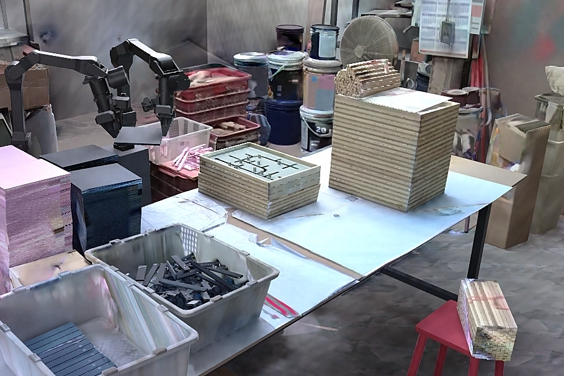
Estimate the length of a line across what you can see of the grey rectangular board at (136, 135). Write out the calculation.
Physical size ≈ 15.8 cm
Opposite edges: (117, 135), (162, 137)
Size in the image = √((162 - 117)² + (137 - 135)²) = 45 px
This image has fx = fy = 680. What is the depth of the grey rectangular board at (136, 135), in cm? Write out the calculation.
Depth = focal length · physical size / size in the image = 680 · 15.8 / 45 = 238.8 cm
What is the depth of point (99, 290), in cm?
193.9
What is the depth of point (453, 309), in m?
2.594
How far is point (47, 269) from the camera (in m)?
1.940
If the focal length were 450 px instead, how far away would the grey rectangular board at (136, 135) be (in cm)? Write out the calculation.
Depth = focal length · physical size / size in the image = 450 · 15.8 / 45 = 158.0 cm
